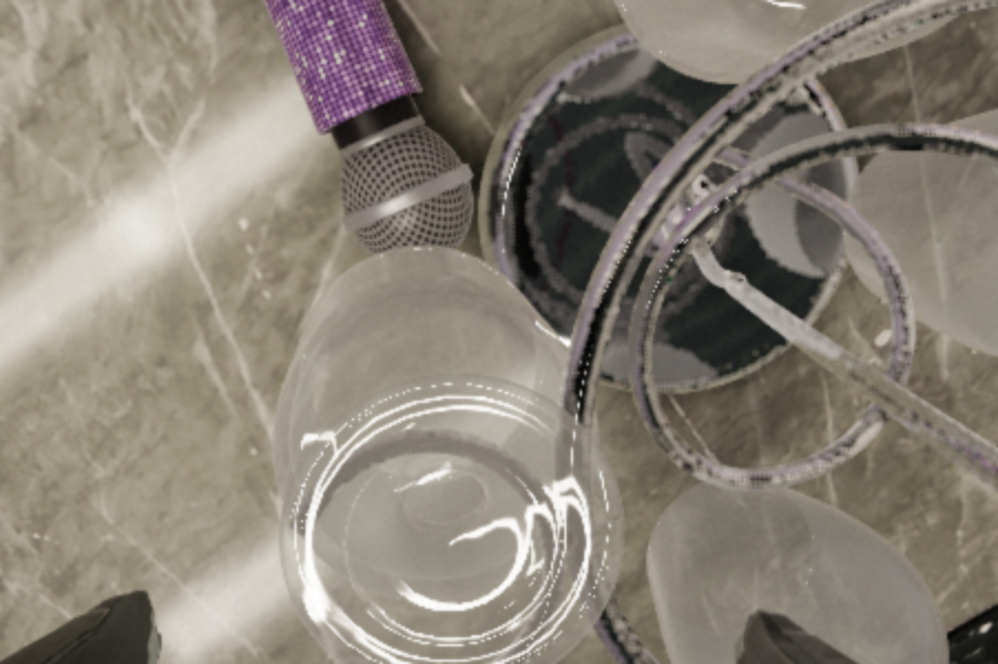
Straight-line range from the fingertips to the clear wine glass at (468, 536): 2.2 cm.
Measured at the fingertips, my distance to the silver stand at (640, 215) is 6.1 cm.
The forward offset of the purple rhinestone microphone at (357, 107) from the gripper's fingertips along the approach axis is 22.1 cm.
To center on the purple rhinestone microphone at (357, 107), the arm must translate left.
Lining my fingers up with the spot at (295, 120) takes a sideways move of 6.1 cm left.
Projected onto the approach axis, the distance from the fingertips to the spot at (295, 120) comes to 25.7 cm.
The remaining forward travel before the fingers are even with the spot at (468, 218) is 21.2 cm.
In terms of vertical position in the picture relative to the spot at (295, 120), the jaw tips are further down.
